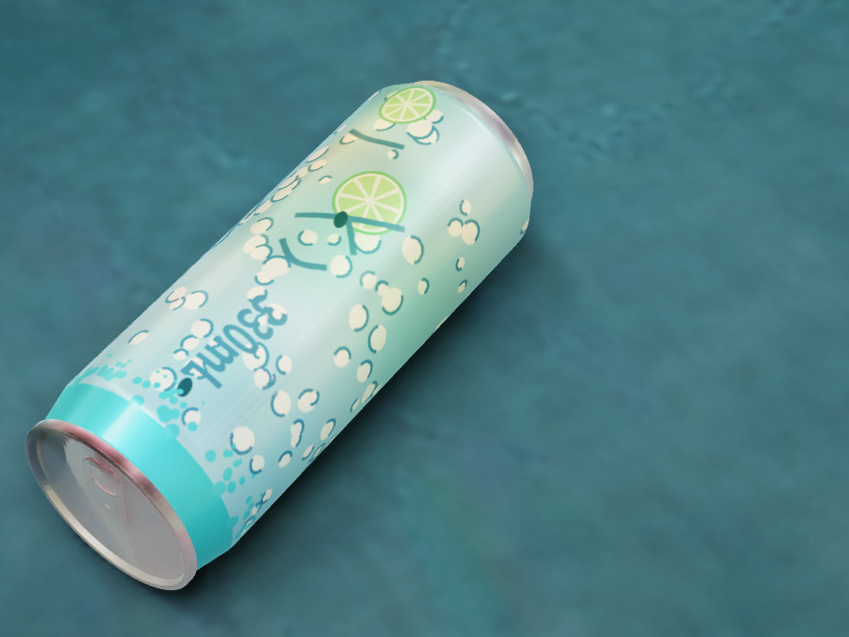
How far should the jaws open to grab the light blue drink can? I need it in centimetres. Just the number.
5.6

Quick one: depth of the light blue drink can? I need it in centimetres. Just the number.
53.2

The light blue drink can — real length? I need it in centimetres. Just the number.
15.4

